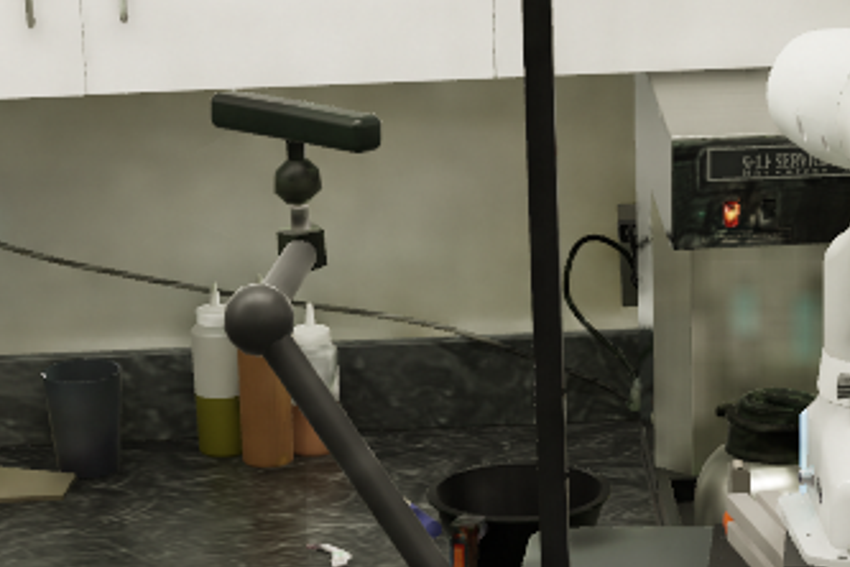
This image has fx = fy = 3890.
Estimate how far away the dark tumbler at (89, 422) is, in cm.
434.8
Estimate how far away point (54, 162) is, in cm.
416.3
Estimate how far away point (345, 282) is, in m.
4.223
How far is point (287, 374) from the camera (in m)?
2.966
